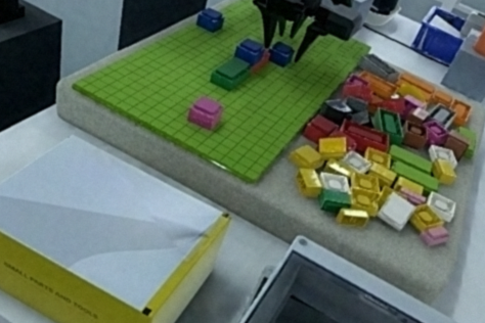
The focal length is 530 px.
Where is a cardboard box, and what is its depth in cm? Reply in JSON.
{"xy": [80, 241], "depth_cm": 43.5}
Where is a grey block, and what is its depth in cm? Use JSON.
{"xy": [482, 72], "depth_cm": 103.9}
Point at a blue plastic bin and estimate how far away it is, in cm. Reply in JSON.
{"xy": [446, 48], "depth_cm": 116.5}
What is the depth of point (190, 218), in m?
0.489
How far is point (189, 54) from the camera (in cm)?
76.8
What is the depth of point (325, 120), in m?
0.703
